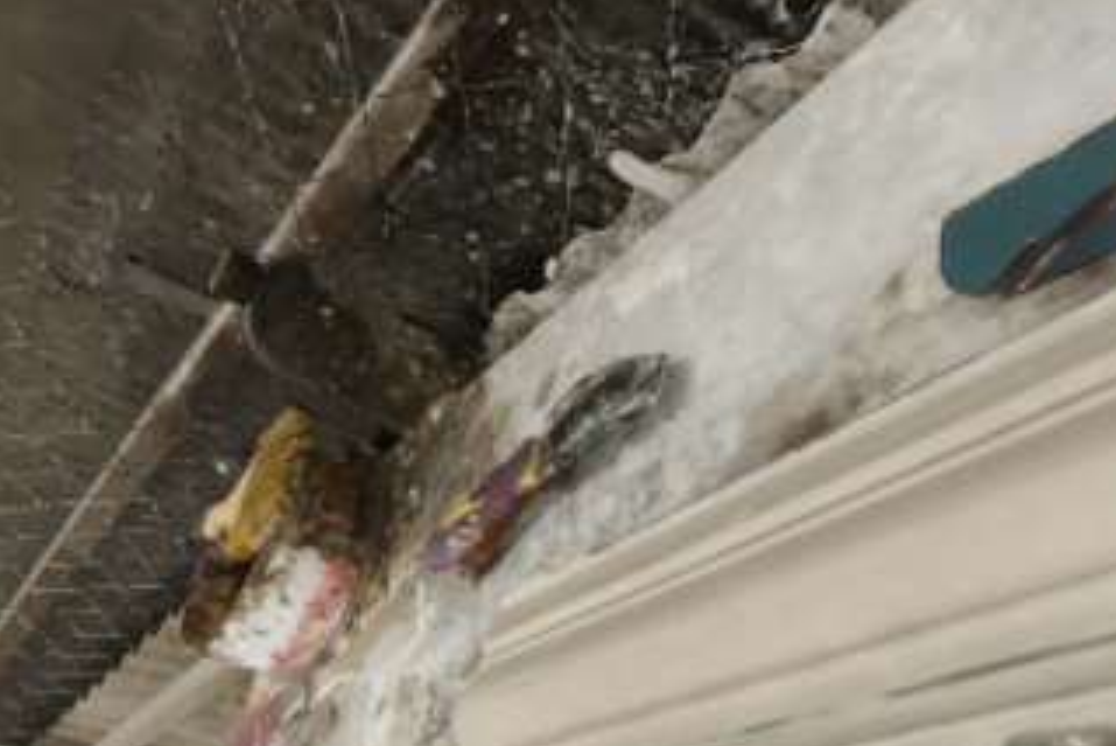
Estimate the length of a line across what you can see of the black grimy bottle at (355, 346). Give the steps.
Real size ≈ 7.5 cm
Edges: (326, 395), (387, 294)
Apparent size = sqrt((387 - 326)^2 + (395 - 294)^2) = 118 px
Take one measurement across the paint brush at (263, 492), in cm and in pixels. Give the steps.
Real size ≈ 9.6 cm
Edges: (223, 546), (314, 424)
Apparent size = sqrt((314 - 223)^2 + (546 - 424)^2) = 152 px
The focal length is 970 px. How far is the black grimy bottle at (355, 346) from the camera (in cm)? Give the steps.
Distance = focal length * real size / apparent size = 970 * 7.5 / 118 = 61.7 cm
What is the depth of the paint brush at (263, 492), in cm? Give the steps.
Distance = focal length * real size / apparent size = 970 * 9.6 / 152 = 61.3 cm
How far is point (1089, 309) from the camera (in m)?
0.246
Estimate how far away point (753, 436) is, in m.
0.355
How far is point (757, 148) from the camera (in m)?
0.432
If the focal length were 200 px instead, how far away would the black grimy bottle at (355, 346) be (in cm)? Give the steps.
Distance = focal length * real size / apparent size = 200 * 7.5 / 118 = 12.7 cm
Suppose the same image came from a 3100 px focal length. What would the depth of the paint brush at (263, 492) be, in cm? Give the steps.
Distance = focal length * real size / apparent size = 3100 * 9.6 / 152 = 195.8 cm
